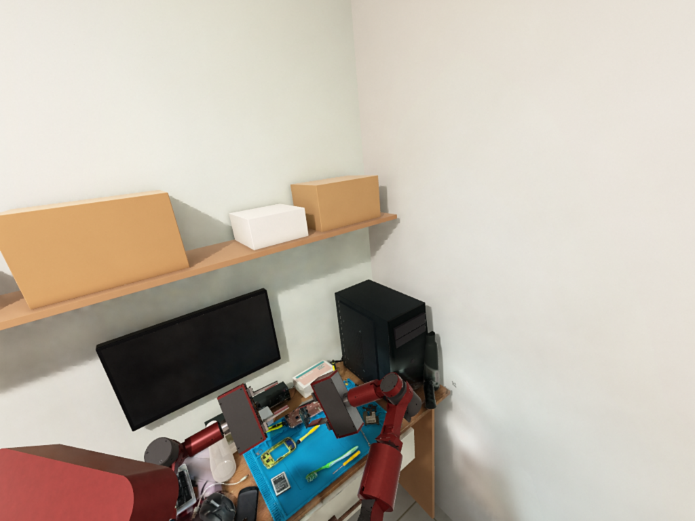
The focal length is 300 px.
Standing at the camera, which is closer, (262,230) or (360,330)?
(262,230)

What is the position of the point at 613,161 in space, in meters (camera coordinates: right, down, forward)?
(0.559, -0.209, 0.632)

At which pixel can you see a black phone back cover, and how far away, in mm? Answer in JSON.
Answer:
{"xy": [249, 506], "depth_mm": 829}

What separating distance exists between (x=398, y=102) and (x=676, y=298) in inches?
35.29

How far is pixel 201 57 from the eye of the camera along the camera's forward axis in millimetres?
850

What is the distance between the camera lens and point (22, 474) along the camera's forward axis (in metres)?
0.22

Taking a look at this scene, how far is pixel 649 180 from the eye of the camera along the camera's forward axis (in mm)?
597

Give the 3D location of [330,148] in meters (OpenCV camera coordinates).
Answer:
(-0.064, -0.429, 1.157)

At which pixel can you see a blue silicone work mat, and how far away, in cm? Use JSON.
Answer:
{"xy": [295, 464], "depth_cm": 93.4}

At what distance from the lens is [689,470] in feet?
2.21

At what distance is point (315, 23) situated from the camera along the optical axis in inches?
40.17

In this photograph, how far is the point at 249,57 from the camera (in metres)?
0.92

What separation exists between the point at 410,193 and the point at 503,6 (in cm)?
54.3

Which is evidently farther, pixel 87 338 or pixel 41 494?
pixel 87 338

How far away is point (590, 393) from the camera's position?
797mm

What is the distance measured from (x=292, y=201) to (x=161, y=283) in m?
0.54

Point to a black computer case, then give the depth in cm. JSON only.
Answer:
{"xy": [374, 349], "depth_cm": 108.3}

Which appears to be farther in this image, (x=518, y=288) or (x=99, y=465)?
(x=518, y=288)

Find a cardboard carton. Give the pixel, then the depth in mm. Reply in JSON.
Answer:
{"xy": [148, 243], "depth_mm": 706}

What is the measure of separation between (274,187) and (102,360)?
712 millimetres

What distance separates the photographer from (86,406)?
0.87 meters
